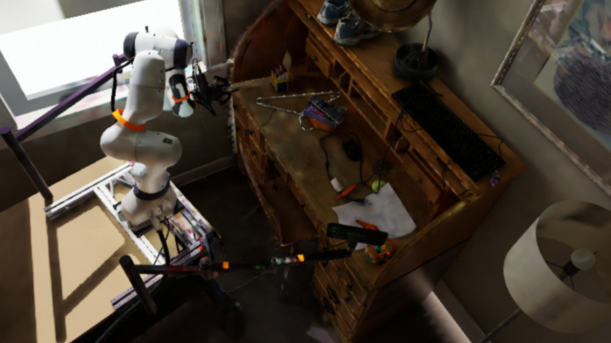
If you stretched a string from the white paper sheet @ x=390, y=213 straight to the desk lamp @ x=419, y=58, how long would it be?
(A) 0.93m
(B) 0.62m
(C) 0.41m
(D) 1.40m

(B) 0.62m

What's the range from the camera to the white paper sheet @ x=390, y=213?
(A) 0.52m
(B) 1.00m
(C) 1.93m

(C) 1.93m

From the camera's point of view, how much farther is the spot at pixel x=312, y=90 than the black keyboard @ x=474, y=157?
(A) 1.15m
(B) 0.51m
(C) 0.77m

(C) 0.77m

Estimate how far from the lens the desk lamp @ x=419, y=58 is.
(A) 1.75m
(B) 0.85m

(A) 1.75m

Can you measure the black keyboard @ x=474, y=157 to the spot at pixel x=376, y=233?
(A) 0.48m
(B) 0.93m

(A) 0.48m

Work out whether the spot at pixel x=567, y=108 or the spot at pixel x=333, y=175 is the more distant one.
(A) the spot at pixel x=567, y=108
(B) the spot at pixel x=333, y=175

(B) the spot at pixel x=333, y=175

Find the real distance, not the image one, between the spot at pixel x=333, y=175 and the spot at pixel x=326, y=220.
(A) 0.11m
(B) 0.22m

(B) 0.22m

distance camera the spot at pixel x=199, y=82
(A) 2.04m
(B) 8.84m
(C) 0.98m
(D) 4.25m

(A) 2.04m

